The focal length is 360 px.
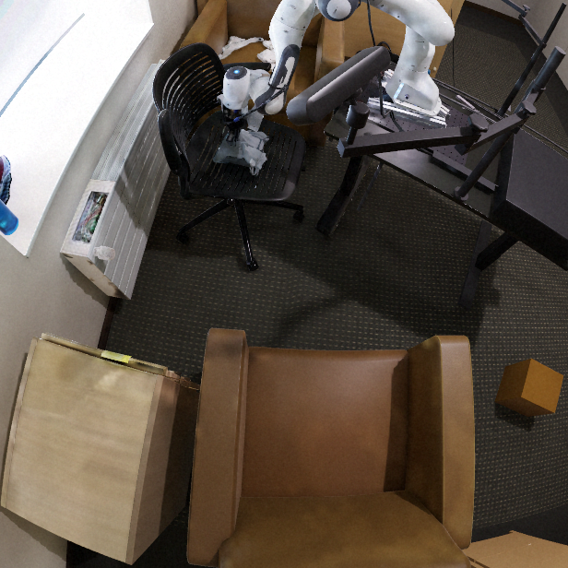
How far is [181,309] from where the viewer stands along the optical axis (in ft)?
5.367

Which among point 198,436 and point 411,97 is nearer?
point 198,436

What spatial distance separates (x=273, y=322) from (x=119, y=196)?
2.831 feet

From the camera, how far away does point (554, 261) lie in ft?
3.366

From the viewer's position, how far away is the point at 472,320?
1707 mm

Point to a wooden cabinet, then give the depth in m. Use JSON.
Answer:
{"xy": [113, 422], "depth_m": 0.792}

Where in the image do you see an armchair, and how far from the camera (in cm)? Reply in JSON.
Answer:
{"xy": [337, 477], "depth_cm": 105.8}

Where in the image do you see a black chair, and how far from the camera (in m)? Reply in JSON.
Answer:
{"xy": [239, 182], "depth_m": 1.410}

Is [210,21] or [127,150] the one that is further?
[210,21]

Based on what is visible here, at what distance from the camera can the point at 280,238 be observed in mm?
1801

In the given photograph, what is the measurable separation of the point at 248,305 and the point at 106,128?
0.996 metres

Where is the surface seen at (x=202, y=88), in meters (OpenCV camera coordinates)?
(-0.322, -0.754, 1.235)

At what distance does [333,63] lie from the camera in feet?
4.555

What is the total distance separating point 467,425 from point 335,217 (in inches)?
46.53

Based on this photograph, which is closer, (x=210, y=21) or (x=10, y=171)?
(x=10, y=171)

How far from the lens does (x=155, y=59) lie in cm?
147.1

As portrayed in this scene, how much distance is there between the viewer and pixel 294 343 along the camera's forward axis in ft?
5.315

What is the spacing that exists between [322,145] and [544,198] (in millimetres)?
1257

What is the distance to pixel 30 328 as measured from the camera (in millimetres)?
948

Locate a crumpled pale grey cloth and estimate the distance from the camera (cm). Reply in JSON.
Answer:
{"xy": [252, 151], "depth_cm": 131.8}

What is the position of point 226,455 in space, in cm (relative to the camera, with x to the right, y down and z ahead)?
(-14.1, 43.6, 83.8)
